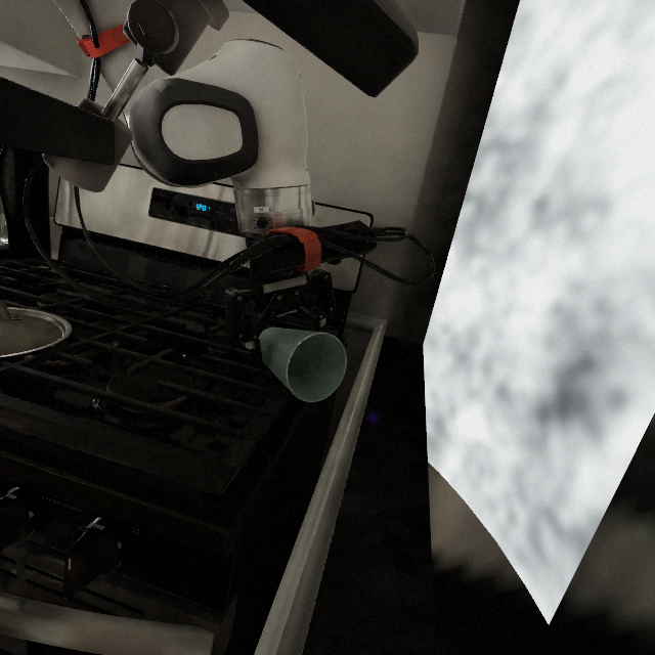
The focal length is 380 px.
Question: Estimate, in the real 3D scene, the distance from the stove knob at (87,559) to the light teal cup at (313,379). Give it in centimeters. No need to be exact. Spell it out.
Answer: Thirty centimetres.

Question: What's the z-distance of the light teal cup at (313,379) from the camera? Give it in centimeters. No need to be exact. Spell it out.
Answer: Fifty-two centimetres.

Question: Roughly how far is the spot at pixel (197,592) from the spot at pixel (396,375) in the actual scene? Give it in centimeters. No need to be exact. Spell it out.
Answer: Forty-seven centimetres.

